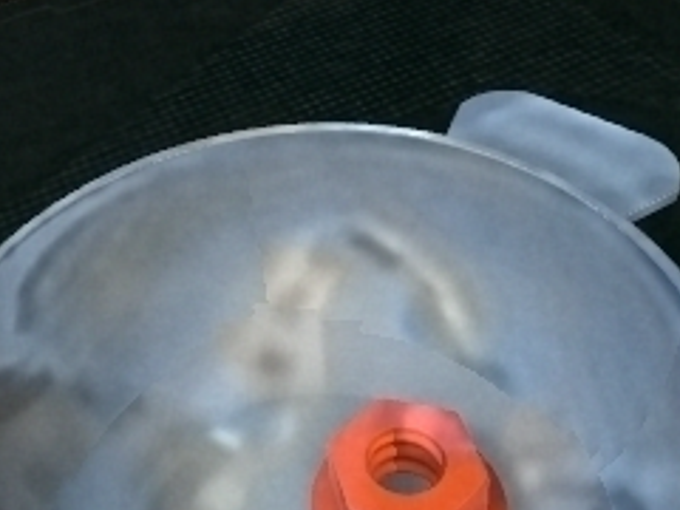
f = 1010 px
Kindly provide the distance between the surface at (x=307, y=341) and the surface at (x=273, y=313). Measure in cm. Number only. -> 0.9
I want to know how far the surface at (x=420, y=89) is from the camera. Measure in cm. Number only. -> 27.9
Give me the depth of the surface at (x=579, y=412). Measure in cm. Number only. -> 18.1
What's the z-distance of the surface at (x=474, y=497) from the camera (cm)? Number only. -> 17.1
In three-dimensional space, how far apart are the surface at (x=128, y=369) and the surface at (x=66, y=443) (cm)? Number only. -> 1.9
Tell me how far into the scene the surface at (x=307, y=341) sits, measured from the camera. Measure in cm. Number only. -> 20.4
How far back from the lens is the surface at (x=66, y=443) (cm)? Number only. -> 18.2
